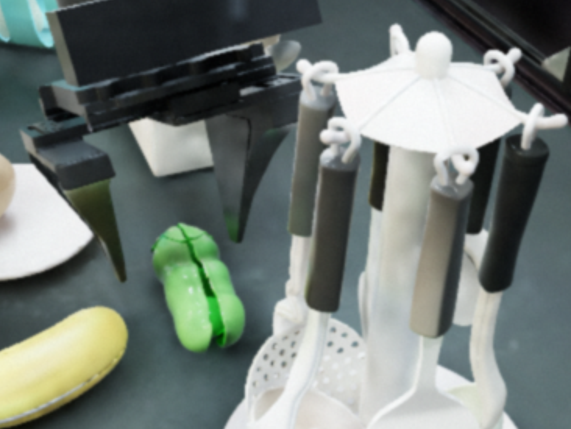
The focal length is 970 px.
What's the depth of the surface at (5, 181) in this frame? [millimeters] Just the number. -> 526
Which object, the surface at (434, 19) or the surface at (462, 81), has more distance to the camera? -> surface at (434, 19)
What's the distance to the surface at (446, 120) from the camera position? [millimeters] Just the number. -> 281
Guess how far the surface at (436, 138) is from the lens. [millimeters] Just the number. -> 280
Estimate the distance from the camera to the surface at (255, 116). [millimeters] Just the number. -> 424
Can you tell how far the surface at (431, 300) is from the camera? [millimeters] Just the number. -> 300
